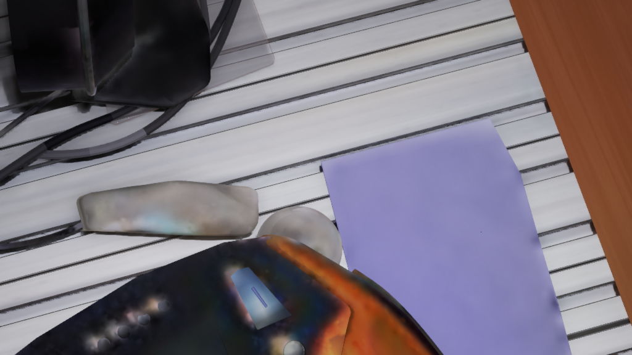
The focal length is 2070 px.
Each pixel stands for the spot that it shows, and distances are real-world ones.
distance from pixel (x=377, y=183) to pixel (x=314, y=312) - 15 cm
pixel (x=377, y=183) distance from lens - 138 cm
pixel (x=257, y=247) camera depth - 127 cm
dist pixel (x=186, y=125) to pixel (x=7, y=58) - 13 cm
pixel (x=186, y=125) distance from viewpoint - 139 cm
pixel (x=484, y=47) depth value - 141 cm
distance from camera to pixel (x=7, y=58) - 139 cm
